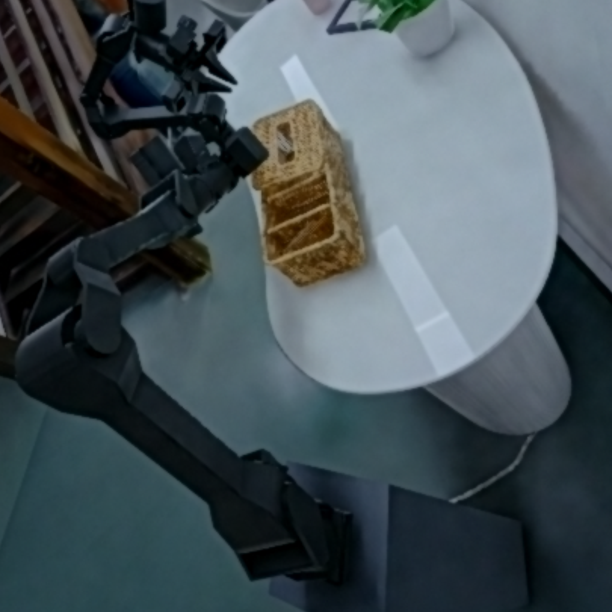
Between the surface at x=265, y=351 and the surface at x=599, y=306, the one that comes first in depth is the surface at x=599, y=306.
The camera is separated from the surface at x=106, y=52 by 0.65 m.
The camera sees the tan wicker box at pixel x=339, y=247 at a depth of 0.61 m.
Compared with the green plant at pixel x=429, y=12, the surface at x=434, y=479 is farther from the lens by 0.61 m.
